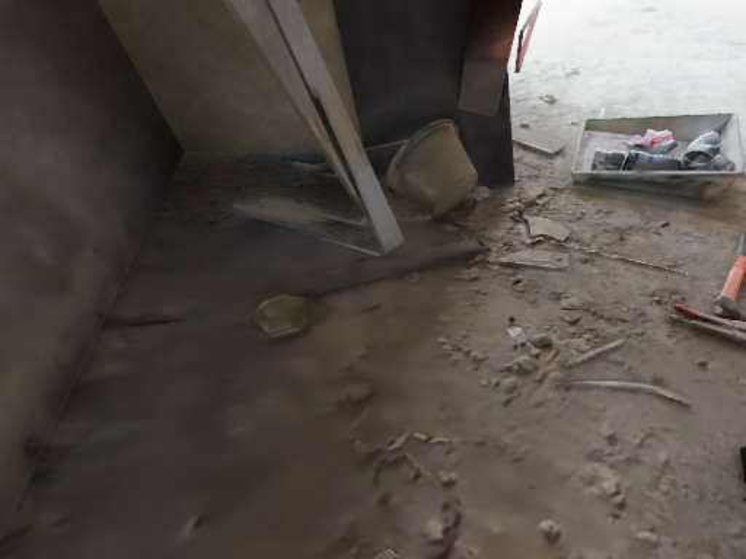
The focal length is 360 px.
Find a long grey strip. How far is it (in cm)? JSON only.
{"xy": [401, 265], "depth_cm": 87.0}
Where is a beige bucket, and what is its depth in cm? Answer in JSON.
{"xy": [432, 171], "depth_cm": 86.8}
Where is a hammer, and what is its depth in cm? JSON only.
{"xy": [726, 299], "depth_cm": 69.7}
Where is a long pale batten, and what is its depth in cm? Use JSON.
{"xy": [321, 76], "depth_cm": 74.7}
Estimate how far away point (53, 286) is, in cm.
75.5
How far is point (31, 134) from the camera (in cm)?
75.7
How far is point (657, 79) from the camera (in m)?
1.297
